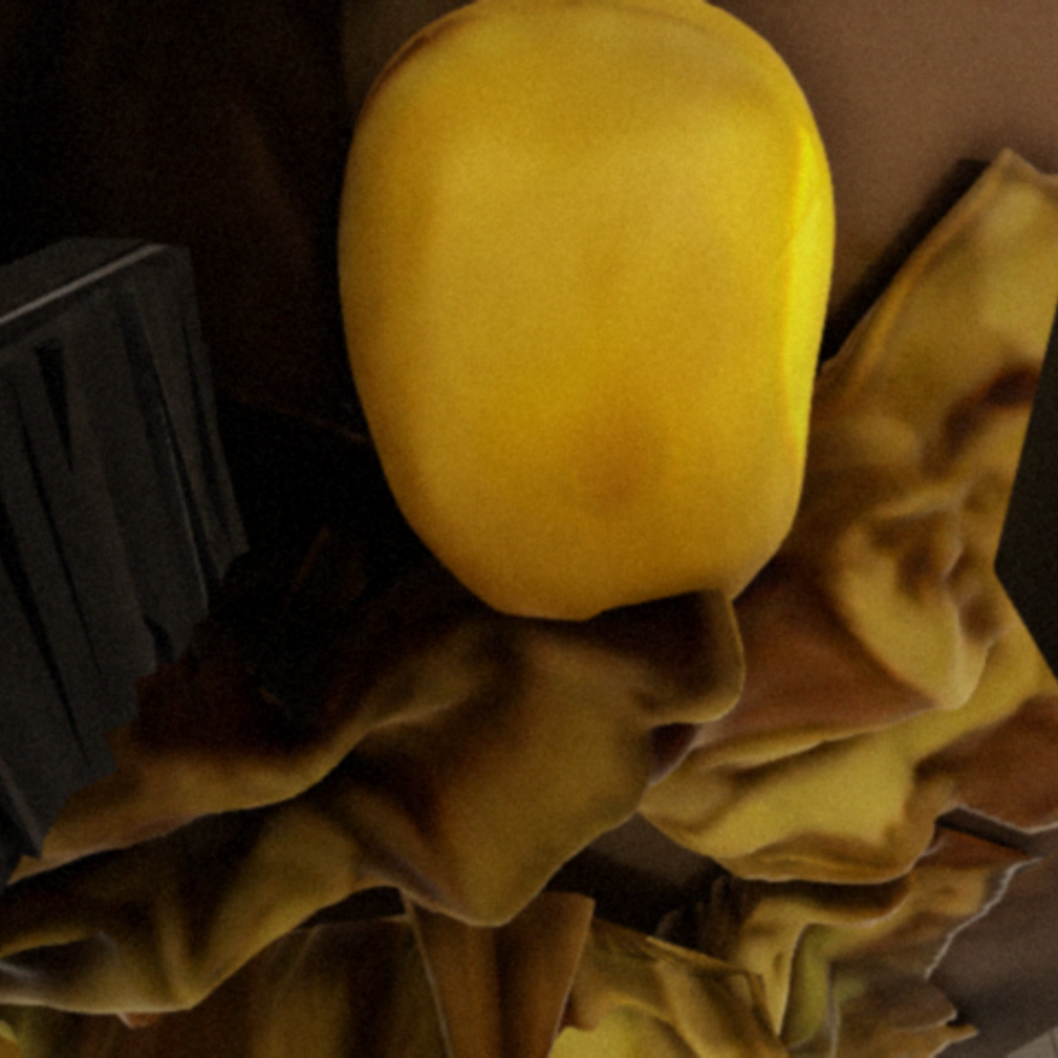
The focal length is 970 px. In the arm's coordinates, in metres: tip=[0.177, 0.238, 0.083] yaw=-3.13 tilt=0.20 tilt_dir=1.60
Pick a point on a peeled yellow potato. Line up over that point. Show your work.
Peeled yellow potato: at (510, 199)
Going straight down, the gripper lands at: (622, 371)
Offset right in the image ≈ -0.010 m
Offset up in the image ≈ 0.013 m
Image right, in the arm's axes = (cos(yaw), sin(yaw)) = (cos(-3.13), sin(-3.13)) = (-1.000, -0.012)
Image up, in the arm's axes = (-sin(yaw), cos(yaw)) = (0.012, -1.000)
Move = offset right · image right + offset up · image up = -0.010 · (-1.000, -0.012) + 0.013 · (0.012, -1.000) = (0.010, -0.013) m
Target = tip + move = (0.177, 0.238) + (0.010, -0.013) = (0.187, 0.225) m
Distance to move = √(0.010² + (-0.013)²) = 0.016 m
Lined up before moving (within 0.02 m)? 0.016 < 0.02, so yes
